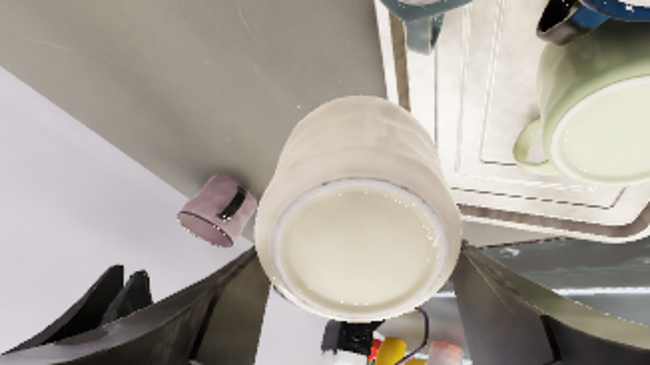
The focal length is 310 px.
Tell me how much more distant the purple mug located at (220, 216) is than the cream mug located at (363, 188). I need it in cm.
about 36.0 cm
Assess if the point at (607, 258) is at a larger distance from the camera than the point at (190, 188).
no
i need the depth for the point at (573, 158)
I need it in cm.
about 16.5 cm
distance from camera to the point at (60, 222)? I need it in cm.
about 60.8 cm
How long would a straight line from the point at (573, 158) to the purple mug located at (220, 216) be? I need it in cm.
about 41.9 cm
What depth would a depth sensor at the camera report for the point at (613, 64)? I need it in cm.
about 13.3 cm
